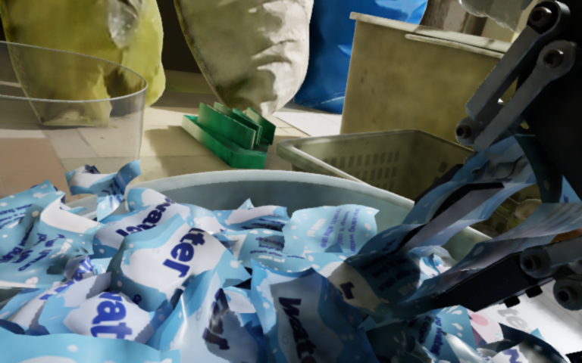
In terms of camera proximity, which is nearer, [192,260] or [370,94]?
[192,260]

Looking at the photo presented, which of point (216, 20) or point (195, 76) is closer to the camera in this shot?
point (216, 20)

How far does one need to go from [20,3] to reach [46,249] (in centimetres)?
74.1

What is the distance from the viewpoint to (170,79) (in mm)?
1427

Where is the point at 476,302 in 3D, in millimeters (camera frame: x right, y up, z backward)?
(68, -45, -167)

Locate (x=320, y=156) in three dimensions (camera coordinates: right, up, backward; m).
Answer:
(0.039, 0.032, -0.595)

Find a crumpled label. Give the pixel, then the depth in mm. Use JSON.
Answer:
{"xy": [66, 235], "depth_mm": 224}

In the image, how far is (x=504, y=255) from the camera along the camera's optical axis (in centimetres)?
17.8

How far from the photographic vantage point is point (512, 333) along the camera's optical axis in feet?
0.79

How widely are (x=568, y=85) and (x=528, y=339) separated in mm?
156

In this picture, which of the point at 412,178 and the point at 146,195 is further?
the point at 412,178

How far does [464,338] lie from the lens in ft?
0.68

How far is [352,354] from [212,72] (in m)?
1.08

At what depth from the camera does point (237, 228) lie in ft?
0.94

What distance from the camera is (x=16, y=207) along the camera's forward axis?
229mm

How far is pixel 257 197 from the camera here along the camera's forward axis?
39.4 cm

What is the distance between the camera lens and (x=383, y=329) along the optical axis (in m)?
0.21

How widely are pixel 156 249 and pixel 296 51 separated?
1.00m
